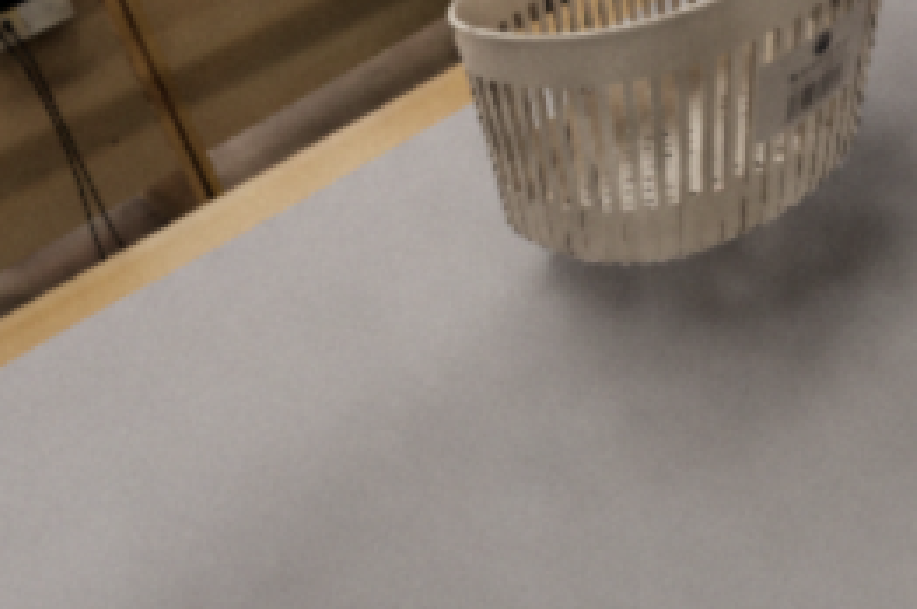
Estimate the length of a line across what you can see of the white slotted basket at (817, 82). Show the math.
Real size ≈ 14.2 cm
Opposite edges: (466, 75), (867, 75)
Apparent size = 867 − 466 = 401 px
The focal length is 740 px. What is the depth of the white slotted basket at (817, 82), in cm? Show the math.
Distance from the camera = focal length × real size ÷ apparent size = 740 × 14.2 ÷ 401 = 26.2 cm
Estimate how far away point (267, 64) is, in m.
1.612
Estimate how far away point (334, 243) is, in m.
0.434
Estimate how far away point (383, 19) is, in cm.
172.0
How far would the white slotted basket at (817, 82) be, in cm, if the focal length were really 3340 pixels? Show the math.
Distance from the camera = focal length × real size ÷ apparent size = 3340 × 14.2 ÷ 401 = 118.3 cm
